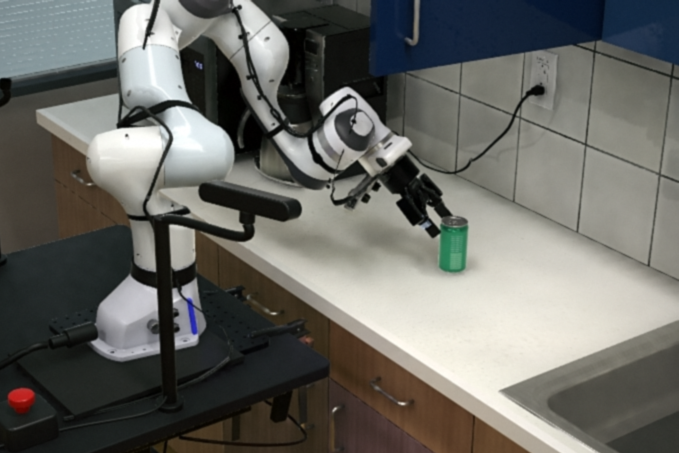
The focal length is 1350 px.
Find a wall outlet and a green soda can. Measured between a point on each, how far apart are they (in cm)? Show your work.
Wall outlet: at (545, 60), depth ≈ 284.9 cm
Green soda can: at (458, 242), depth ≈ 268.7 cm
Difference in the image plane ≈ 43.5 cm
Depth difference = 284.9 - 268.7 = 16.2 cm
Distance = √(difference in the image plane² + depth difference²) = √(43.5² + 16.2²) = 46.4 cm
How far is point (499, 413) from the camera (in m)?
2.244
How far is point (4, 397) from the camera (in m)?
2.288
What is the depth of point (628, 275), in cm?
271.1
